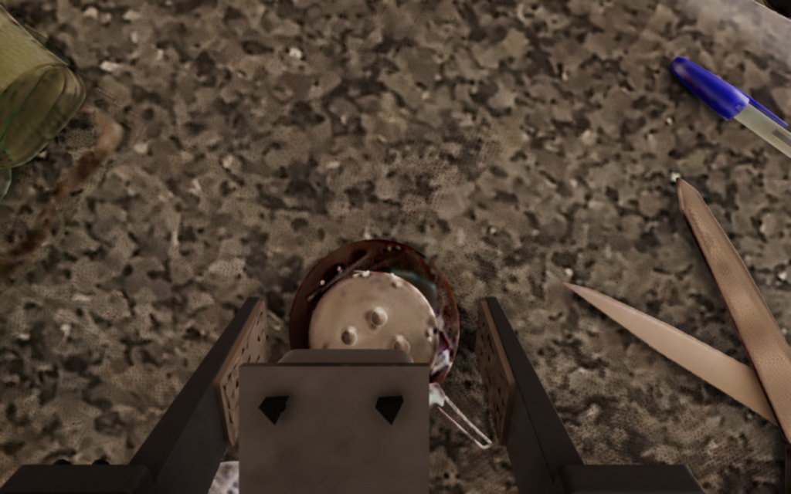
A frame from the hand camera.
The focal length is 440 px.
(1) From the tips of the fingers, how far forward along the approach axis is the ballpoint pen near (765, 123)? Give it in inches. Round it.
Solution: Estimated 2 inches.
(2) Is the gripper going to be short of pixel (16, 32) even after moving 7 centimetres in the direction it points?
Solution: no
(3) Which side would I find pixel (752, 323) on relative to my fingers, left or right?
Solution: Pixel (752, 323)? right.
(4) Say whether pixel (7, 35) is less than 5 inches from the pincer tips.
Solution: no
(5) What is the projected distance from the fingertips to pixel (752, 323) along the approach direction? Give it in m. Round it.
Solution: That'd be 0.01 metres.
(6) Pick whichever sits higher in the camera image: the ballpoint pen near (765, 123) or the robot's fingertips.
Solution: The ballpoint pen near (765, 123) is higher in the camera image.
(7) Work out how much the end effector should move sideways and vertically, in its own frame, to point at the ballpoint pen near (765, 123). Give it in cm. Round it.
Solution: Move 17 centimetres to the right and 7 centimetres up.
